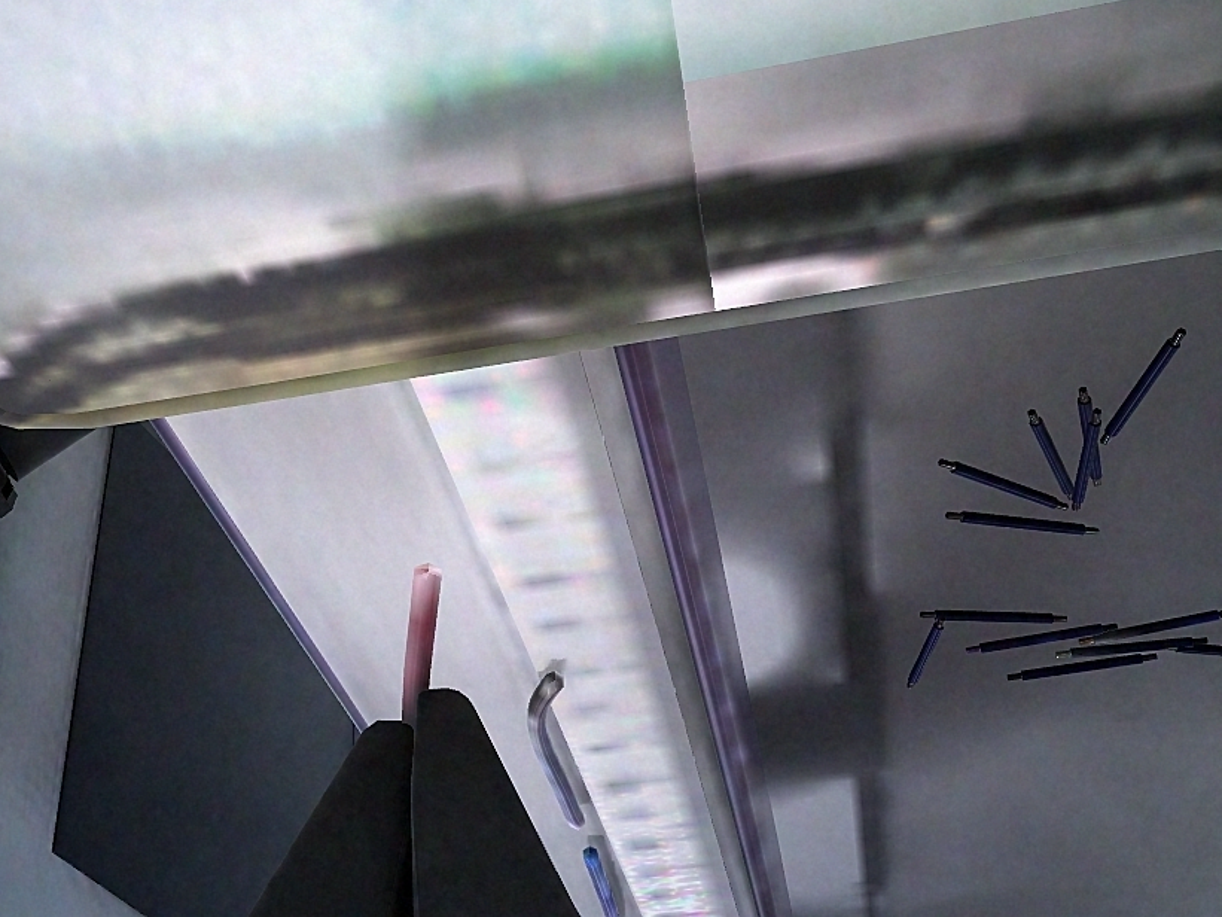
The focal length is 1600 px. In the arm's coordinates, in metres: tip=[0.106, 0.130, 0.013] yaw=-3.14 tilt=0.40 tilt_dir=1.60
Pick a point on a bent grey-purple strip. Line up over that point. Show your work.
Bent grey-purple strip: pixel (564, 788)
Spot straight below the gripper: (419, 419)
Error right in the image ≈ 0.016 m
Error up in the image ≈ -0.069 m
Image right, in the arm's axes = (cos(yaw), sin(yaw)) = (cos(-3.14), sin(-3.14)) = (-1.000, -0.002)
Image up, in the arm's axes = (-sin(yaw), cos(yaw)) = (0.002, -1.000)
Move = error right × image right + error up × image up = 0.016 × (-1.000, -0.002) + (-0.069) × (0.002, -1.000) = (-0.016, 0.069) m
Target = tip + move = (0.106, 0.130) + (-0.016, 0.069) = (0.090, 0.199) m
Length of the move = √((-0.016)² + 0.069²) = 0.071 m
Already lined up (within 0.02 m)? 0.071 ≥ 0.02, so no
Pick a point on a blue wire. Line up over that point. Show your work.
Blue wire: pixel (1041, 523)
Spot straight below the gripper: (419, 419)
Error right in the image ≈ 0.092 m
Error up in the image ≈ -0.097 m
Image right, in the arm's axes = (cos(yaw), sin(yaw)) = (cos(-3.14), sin(-3.14)) = (-1.000, -0.002)
Image up, in the arm's axes = (-sin(yaw), cos(yaw)) = (0.002, -1.000)
Move = error right × image right + error up × image up = 0.092 × (-1.000, -0.002) + (-0.097) × (0.002, -1.000) = (-0.092, 0.097) m
Target = tip + move = (0.106, 0.130) + (-0.092, 0.097) = (0.014, 0.227) m
Length of the move = √((-0.092)² + 0.097²) = 0.134 m
Already lined up (within 0.02 m)? 0.134 ≥ 0.02, so no
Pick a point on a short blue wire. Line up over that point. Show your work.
Short blue wire: pixel (997, 484)
Spot straight below the gripper: (419, 419)
Error right in the image ≈ 0.081 m
Error up in the image ≈ -0.085 m
Image right, in the arm's axes = (cos(yaw), sin(yaw)) = (cos(-3.14), sin(-3.14)) = (-1.000, -0.002)
Image up, in the arm's axes = (-sin(yaw), cos(yaw)) = (0.002, -1.000)
Move = error right × image right + error up × image up = 0.081 × (-1.000, -0.002) + (-0.085) × (0.002, -1.000) = (-0.081, 0.085) m
Target = tip + move = (0.106, 0.130) + (-0.081, 0.085) = (0.025, 0.215) m
Length of the move = √((-0.081)² + 0.085²) = 0.117 m
Already lined up (within 0.02 m)? 0.117 ≥ 0.02, so no
